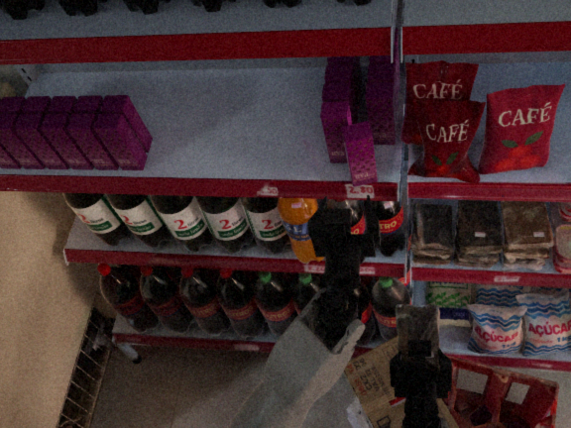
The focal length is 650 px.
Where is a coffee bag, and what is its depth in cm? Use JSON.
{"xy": [508, 131], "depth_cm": 109.5}
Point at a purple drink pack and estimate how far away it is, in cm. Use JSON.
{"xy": [363, 162], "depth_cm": 115.8}
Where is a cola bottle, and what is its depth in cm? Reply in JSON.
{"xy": [164, 287], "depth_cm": 169.4}
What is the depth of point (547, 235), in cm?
134.6
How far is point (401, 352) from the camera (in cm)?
131.7
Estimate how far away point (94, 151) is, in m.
1.28
